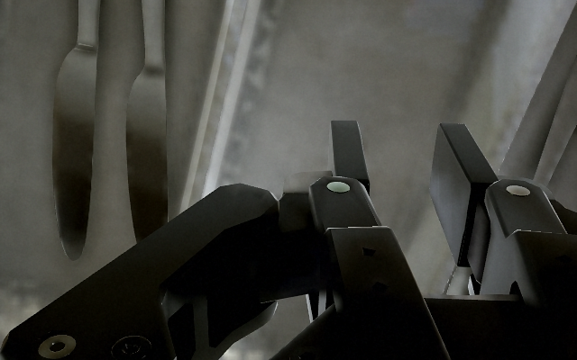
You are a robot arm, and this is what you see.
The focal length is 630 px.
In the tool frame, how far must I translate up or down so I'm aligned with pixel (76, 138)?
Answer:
down by 5.0 centimetres
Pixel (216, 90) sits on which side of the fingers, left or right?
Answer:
left
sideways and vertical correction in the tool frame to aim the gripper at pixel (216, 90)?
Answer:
left by 5.8 centimetres, then down by 1.0 centimetres
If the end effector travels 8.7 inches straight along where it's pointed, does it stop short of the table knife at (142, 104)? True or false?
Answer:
false
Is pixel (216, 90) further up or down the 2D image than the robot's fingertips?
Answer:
up
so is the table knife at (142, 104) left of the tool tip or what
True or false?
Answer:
true
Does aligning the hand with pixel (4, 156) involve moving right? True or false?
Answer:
false
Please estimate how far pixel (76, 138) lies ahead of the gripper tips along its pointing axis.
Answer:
12.5 centimetres
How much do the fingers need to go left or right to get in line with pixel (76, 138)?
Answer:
left by 13.4 centimetres
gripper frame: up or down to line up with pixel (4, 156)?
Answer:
down
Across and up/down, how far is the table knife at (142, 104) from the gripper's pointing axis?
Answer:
left by 10.0 centimetres, then down by 3.2 centimetres
